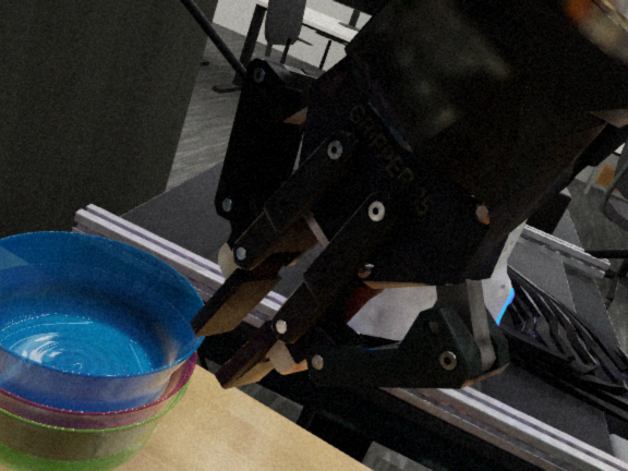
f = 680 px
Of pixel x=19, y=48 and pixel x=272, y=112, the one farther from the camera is pixel x=19, y=48.
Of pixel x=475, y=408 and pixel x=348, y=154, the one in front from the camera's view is pixel x=348, y=154.
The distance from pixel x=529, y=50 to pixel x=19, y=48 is 138.4 centimeters.
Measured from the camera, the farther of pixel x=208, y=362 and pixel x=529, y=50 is pixel x=208, y=362.
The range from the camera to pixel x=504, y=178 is 17.5 centimeters.
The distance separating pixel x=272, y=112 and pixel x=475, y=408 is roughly 37.4 centimeters.
